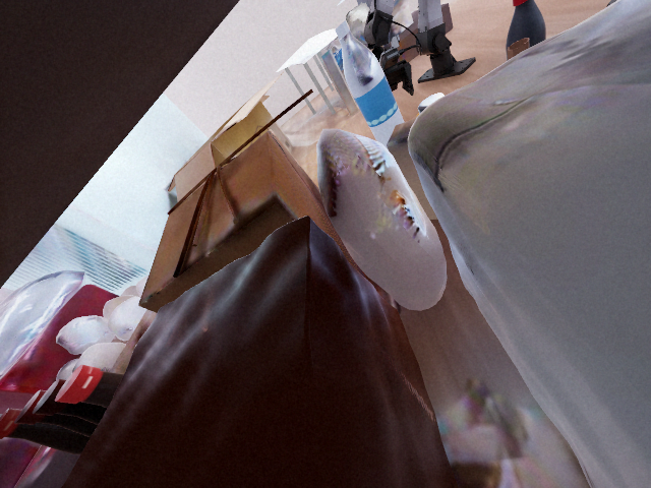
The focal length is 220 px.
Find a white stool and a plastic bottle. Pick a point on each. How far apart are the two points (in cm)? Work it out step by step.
White stool: pixel (307, 53), depth ≈ 99.7 cm
Plastic bottle: pixel (365, 92), depth ≈ 56.3 cm
Offset across the image ≈ 50.3 cm
Depth offset = 99.7 − 56.3 = 43.4 cm
Straight-line distance = √(offset across the image² + depth offset²) = √(50.3² + 43.4²) = 66.4 cm
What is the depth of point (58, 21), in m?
0.053
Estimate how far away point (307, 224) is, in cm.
23.7
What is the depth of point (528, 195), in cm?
9.1
